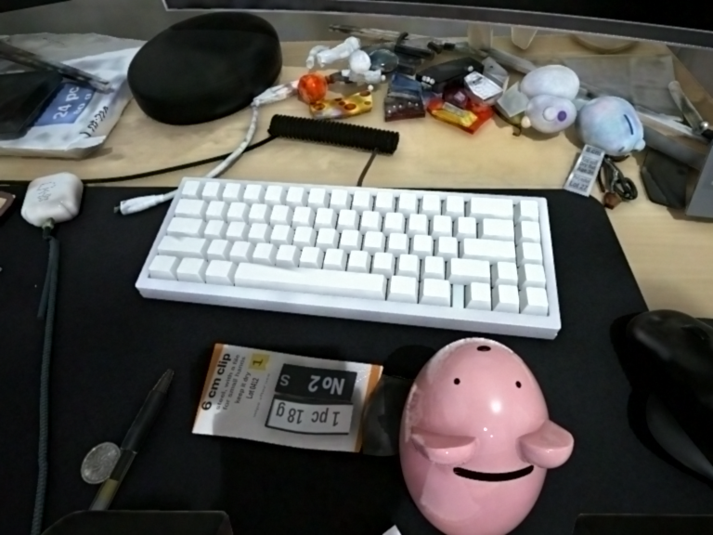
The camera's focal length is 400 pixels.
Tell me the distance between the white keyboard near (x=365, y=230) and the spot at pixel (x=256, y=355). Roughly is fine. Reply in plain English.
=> About 13 centimeters, straight-line.
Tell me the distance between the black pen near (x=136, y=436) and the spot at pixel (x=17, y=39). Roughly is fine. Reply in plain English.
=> About 68 centimeters, straight-line.
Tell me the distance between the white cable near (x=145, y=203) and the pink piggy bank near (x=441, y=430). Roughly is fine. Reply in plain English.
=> About 35 centimeters, straight-line.
